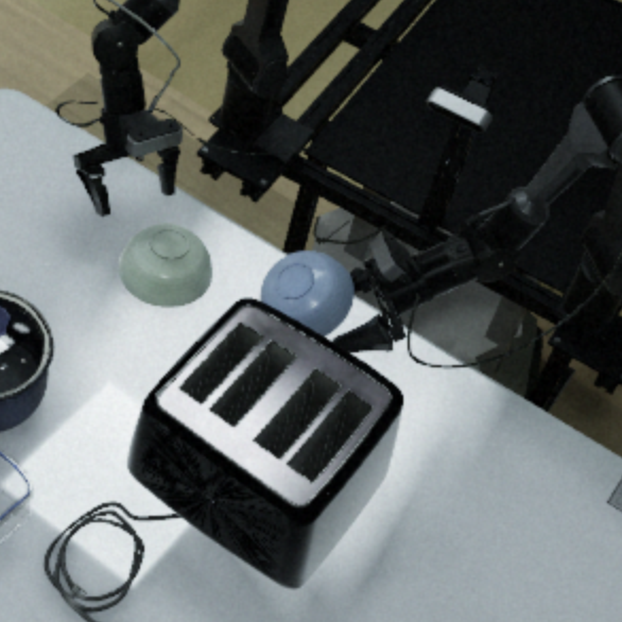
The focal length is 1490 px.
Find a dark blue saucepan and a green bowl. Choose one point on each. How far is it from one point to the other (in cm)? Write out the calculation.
Dark blue saucepan: at (11, 417), depth ≈ 184.6 cm
Green bowl: at (168, 253), depth ≈ 201.3 cm
Offset in the image plane ≈ 28.1 cm
Depth offset = 201.3 − 184.6 = 16.7 cm
Distance = √(offset in the image plane² + depth offset²) = √(28.1² + 16.7²) = 32.7 cm
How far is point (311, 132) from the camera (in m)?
2.277
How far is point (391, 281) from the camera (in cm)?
189.0
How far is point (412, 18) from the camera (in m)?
2.554
